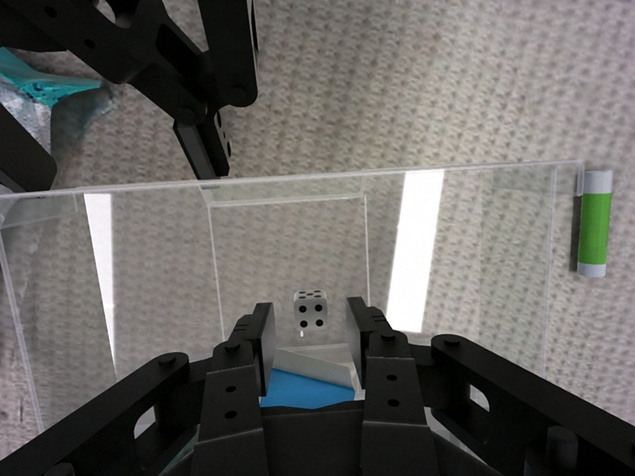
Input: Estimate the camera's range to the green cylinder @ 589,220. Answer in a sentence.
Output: The picture puts the green cylinder @ 589,220 at a depth of 234 millimeters.
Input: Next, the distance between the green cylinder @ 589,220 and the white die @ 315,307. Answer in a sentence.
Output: The real-world distance between the green cylinder @ 589,220 and the white die @ 315,307 is approximately 203 millimeters.
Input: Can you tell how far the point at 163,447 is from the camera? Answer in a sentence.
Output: The distance from the camera to the point at 163,447 is 96 millimeters.
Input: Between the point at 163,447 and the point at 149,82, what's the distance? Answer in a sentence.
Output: In the real scene, the point at 163,447 and the point at 149,82 are separated by 105 millimeters, point to point.
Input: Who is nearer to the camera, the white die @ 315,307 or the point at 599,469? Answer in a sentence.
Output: For the white die @ 315,307 versus the point at 599,469, closer to the camera is the point at 599,469.
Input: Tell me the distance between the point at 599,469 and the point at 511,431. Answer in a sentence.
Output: The Euclidean distance from the point at 599,469 to the point at 511,431 measures 19 millimeters.
